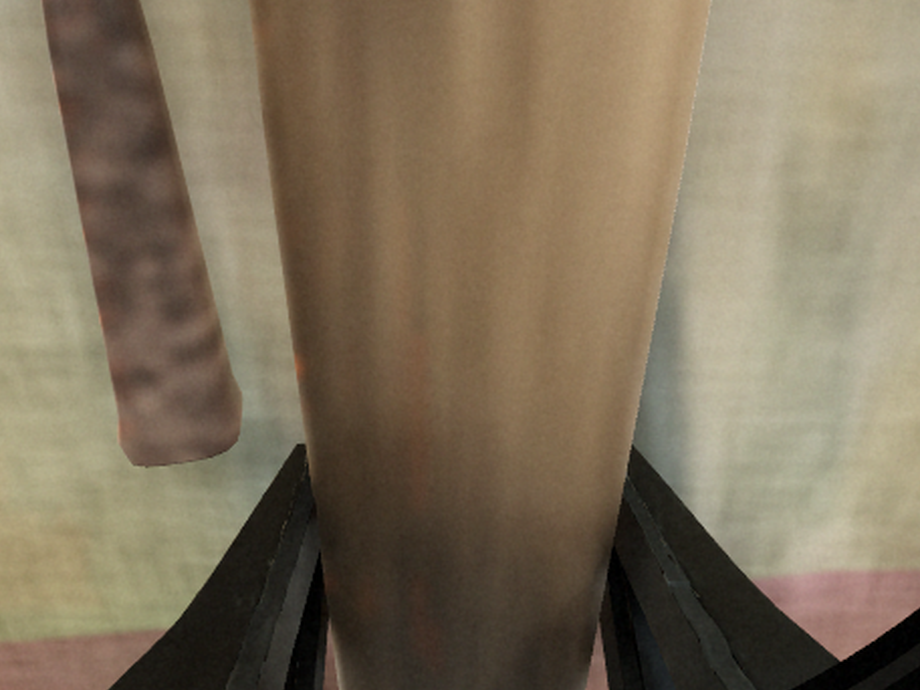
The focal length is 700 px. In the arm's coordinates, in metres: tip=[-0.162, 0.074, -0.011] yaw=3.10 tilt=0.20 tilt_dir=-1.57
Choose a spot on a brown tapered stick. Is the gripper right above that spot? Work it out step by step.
Brown tapered stick: pixel (116, 180)
Going straight down, the gripper lands at: (461, 447)
Gap right in the image ≈ -0.042 m
Gap up in the image ≈ 0.049 m
Image right, in the arm's axes = (cos(yaw), sin(yaw)) = (cos(3.10), sin(3.10)) = (-0.999, 0.042)
Image up, in the arm's axes = (-sin(yaw), cos(yaw)) = (-0.042, -0.999)
Move = gap right * image right + gap up * image up = -0.042 * (-0.999, 0.042) + 0.049 * (-0.042, -0.999) = (0.040, -0.051) m
Target = tip + move = (-0.162, 0.074) + (0.040, -0.051) = (-0.122, 0.023) m
Length of the move = sqrt(0.040^2 + (-0.051)^2) = 0.065 m
Lined up (within 0.02 m)? 0.065 >= 0.02, so no
